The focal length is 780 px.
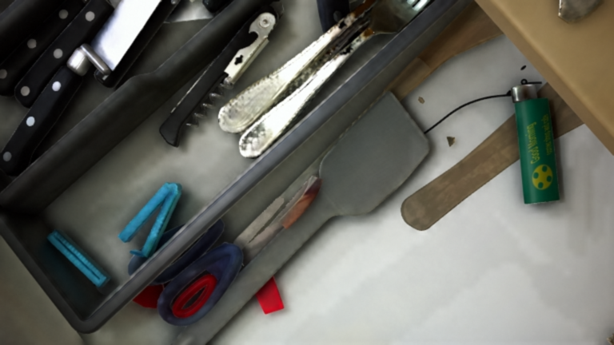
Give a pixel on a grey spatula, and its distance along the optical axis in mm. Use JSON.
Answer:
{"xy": [392, 147], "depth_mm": 568}

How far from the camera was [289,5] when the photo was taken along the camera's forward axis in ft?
1.96

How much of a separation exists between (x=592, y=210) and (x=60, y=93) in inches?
15.91

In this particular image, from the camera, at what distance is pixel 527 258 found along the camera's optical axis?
559mm

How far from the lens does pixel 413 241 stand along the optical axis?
572 mm

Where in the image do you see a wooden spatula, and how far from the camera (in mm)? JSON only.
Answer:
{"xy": [429, 202], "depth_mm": 572}

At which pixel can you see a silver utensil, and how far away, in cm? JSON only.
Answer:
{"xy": [281, 120], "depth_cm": 57.8}

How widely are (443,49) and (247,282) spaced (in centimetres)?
22.5

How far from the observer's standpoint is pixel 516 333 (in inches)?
21.89

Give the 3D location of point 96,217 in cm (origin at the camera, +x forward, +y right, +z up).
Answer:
(60.2, -16.3, -3.5)

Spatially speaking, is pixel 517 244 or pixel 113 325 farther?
pixel 113 325

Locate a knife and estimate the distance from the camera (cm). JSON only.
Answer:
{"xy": [12, 163], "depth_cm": 60.1}

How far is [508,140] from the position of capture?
56.8 centimetres

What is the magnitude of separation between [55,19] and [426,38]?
0.29 m

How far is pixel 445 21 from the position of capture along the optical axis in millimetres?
584

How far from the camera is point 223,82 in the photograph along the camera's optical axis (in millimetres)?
598

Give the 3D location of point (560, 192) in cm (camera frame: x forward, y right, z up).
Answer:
(56.0, 18.2, -1.4)

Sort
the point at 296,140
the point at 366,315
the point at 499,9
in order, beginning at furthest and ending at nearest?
the point at 366,315, the point at 296,140, the point at 499,9

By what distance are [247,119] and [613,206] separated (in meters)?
0.27

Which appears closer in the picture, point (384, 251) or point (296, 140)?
point (296, 140)

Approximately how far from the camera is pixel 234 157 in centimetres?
58.8
